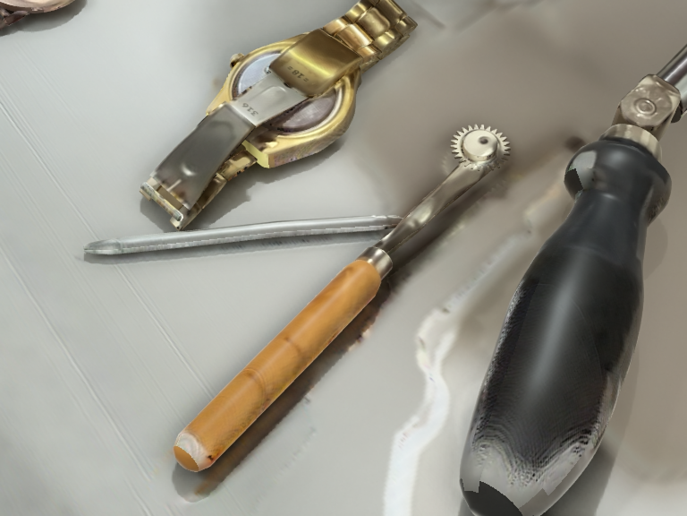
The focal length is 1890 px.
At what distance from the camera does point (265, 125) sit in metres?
0.595

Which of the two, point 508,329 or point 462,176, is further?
point 462,176

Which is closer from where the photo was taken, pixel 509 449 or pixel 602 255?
pixel 509 449

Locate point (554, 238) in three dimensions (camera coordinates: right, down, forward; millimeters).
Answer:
(62, -6, 561)

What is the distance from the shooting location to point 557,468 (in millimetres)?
518

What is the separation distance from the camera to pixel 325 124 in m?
0.598

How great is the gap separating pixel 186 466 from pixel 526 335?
103 mm

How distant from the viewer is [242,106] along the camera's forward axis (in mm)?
590

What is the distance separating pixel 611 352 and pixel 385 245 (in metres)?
0.080

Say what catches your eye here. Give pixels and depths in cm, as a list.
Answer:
- gold watch (302, 73): 60.5 cm
- tracing wheel (338, 303): 55.7 cm

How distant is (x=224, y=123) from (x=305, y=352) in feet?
0.266

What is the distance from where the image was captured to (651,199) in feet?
1.886

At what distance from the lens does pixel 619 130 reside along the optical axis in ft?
1.920

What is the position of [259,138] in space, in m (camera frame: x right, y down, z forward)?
(-0.026, -0.037, 0.593)

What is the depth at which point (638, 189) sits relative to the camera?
572 millimetres

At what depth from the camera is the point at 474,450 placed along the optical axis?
52.1 centimetres

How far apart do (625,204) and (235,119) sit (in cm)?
12.2

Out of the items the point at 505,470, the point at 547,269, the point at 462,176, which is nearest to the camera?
the point at 505,470
